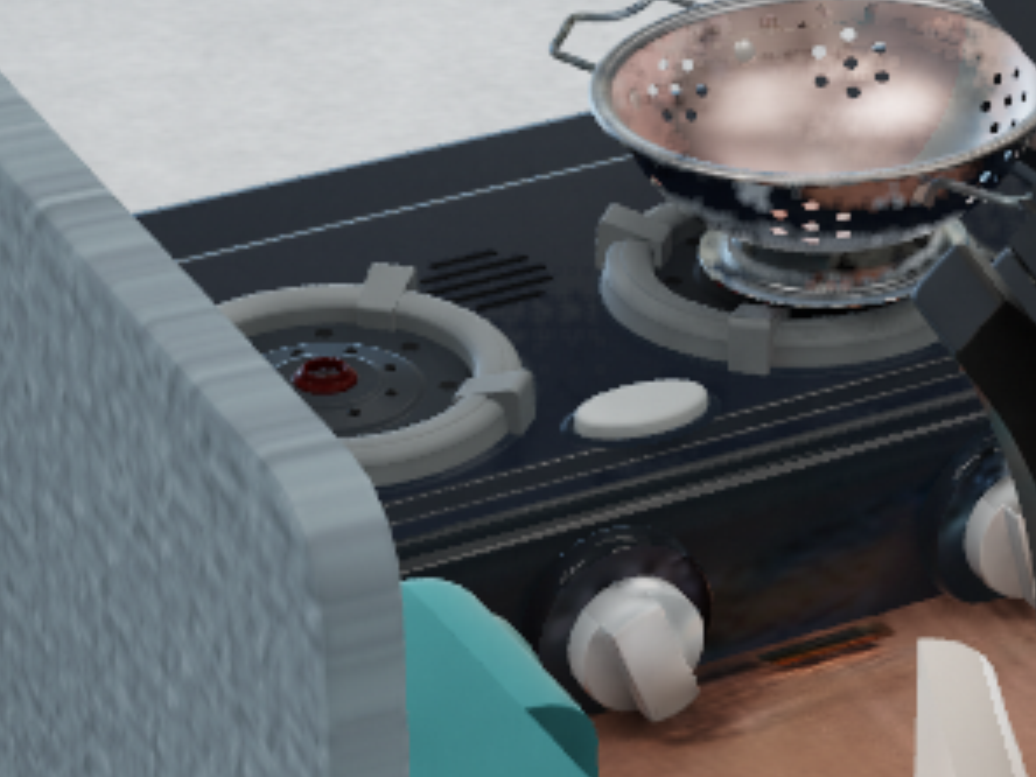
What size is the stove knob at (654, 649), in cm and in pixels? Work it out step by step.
Actual size ≈ 2.9 cm
Edge pixels: (567, 649), (703, 649)
Size in pixels = 703 - 567 = 136 px
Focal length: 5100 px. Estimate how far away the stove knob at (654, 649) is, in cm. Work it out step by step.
Depth = focal length × actual size / size in pixels = 5100 × 2.9 / 136 = 108.8 cm
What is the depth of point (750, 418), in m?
1.04
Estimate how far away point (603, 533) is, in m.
1.01
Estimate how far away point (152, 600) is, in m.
0.52
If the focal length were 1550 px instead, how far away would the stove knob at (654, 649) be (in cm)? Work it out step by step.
Depth = focal length × actual size / size in pixels = 1550 × 2.9 / 136 = 33.1 cm
